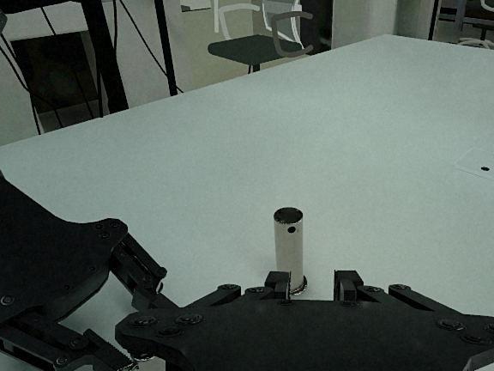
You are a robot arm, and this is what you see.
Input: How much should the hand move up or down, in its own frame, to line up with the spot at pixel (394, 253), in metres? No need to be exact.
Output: Down 0.02 m.
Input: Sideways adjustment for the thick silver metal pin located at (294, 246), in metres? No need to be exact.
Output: Left 0.01 m.
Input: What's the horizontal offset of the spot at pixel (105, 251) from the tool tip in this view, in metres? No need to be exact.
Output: Left 0.12 m.
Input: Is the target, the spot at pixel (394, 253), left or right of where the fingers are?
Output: Right.
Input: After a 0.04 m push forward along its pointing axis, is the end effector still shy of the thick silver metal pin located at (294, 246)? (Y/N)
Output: Y.
